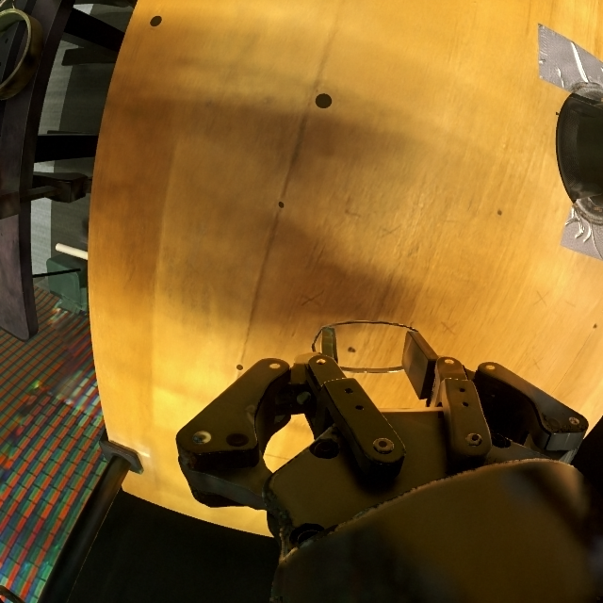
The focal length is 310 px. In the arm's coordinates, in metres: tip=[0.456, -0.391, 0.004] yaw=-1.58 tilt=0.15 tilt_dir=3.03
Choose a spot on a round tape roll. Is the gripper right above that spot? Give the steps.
Round tape roll: pixel (22, 83)
Going straight down, the gripper lands at: (360, 310)
Error right in the image ≈ -0.292 m
Error up in the image ≈ 0.199 m
Image right, in the arm's axes = (cos(yaw), sin(yaw)) = (cos(-1.58), sin(-1.58)) = (-0.009, -1.000)
Image up, in the arm's axes = (-sin(yaw), cos(yaw)) = (1.000, -0.009)
Move = error right · image right + error up · image up = -0.292 · (-0.009, -1.000) + 0.199 · (1.000, -0.009) = (0.202, 0.290) m
Goal = tip + move = (0.456, -0.391) + (0.202, 0.290) = (0.658, -0.101) m
Distance to move = √(0.202² + 0.290²) = 0.353 m
Lined up (within 0.02 m)? 0.353 ≥ 0.02, so no
